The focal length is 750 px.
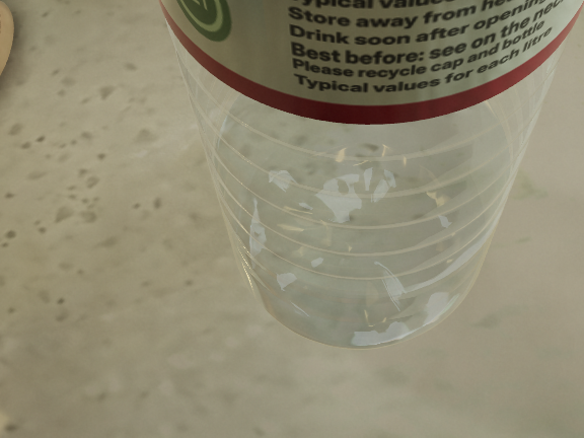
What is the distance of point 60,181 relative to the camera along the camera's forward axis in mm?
208

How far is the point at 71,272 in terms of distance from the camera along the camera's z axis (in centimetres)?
19.5

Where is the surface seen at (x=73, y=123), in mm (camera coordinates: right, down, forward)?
(-62, -27, 217)

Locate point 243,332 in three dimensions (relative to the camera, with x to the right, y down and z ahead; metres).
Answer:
(-0.012, 0.028, 0.186)

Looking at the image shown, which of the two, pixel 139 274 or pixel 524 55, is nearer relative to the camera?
pixel 524 55

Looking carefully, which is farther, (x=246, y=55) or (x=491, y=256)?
(x=491, y=256)

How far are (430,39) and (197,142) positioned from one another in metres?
0.138

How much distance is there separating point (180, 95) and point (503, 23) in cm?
14.9

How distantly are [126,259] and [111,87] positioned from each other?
56mm

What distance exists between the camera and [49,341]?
187mm

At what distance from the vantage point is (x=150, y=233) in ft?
0.655

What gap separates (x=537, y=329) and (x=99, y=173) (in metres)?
0.123

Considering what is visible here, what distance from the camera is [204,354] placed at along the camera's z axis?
18.4 centimetres

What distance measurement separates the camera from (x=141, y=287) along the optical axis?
0.193 meters

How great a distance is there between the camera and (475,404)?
17.6 cm

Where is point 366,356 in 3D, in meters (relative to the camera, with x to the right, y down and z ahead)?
(0.018, 0.033, 0.182)

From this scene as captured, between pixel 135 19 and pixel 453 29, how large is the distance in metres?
0.172

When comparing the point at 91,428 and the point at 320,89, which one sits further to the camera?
the point at 91,428

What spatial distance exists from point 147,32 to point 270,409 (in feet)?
0.399

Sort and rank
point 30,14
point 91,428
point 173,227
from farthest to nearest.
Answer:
point 30,14 > point 173,227 > point 91,428

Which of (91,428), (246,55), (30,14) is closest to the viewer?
(246,55)

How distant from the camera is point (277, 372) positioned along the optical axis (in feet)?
0.595

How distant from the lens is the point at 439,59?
3.34 inches
